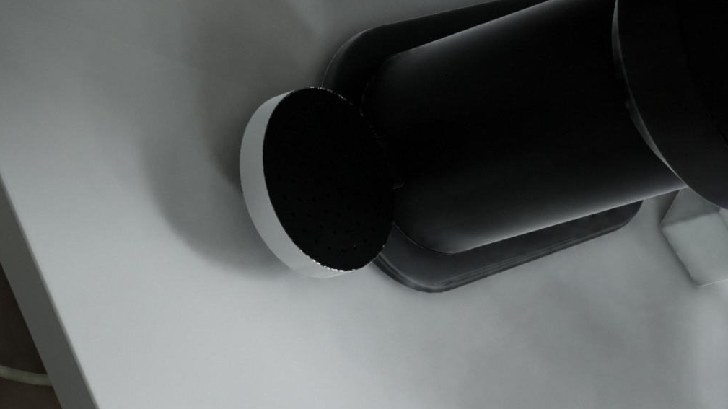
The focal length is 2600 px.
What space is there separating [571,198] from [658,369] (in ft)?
0.806

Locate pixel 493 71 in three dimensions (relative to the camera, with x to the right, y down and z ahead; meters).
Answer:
(0.060, -0.062, 1.215)

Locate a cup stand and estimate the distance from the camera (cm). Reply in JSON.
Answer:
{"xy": [271, 226], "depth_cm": 118.4}

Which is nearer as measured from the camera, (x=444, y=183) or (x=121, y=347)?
(x=121, y=347)

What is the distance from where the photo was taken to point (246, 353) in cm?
119.6

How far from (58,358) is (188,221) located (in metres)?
0.101

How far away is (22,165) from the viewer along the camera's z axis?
3.677ft

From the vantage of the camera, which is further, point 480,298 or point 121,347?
point 480,298

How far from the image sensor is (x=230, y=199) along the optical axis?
1.212 meters

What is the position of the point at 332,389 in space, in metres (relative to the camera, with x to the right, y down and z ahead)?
(-0.015, 0.088, 1.234)

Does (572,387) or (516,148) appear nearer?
(516,148)

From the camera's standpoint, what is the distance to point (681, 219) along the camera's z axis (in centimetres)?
145.5

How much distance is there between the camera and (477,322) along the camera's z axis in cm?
132.7

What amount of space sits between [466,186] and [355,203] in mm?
55

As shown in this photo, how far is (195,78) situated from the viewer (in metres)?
1.213

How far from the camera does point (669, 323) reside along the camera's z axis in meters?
1.452

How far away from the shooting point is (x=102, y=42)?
46.20 inches

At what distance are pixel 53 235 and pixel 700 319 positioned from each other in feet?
1.581
